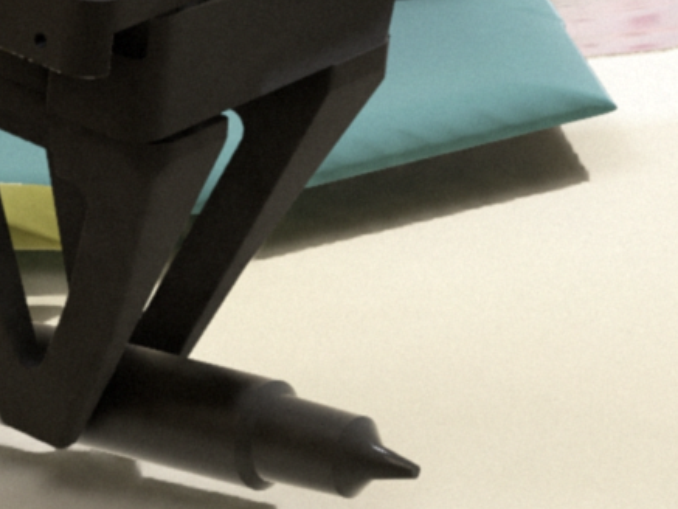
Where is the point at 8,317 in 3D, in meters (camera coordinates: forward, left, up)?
(0.862, 0.056, -0.011)

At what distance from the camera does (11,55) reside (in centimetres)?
82.1

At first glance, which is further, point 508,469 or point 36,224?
point 36,224

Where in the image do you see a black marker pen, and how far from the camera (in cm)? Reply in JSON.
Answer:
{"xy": [157, 402], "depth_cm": 85.8}

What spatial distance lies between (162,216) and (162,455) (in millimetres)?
53

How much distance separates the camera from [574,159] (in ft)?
3.395

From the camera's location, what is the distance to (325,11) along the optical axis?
2.760 ft

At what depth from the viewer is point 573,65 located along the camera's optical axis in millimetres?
1037

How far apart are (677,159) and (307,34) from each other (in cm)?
20.8

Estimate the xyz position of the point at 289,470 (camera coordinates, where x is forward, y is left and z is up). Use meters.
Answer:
(0.847, 0.008, -0.036)

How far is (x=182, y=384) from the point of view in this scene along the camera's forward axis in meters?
0.858

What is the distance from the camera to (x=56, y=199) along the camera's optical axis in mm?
885

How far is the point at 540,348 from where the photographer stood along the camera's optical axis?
931mm

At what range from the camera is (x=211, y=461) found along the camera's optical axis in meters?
0.854

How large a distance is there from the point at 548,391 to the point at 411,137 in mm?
103

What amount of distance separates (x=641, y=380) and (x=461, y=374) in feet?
0.108
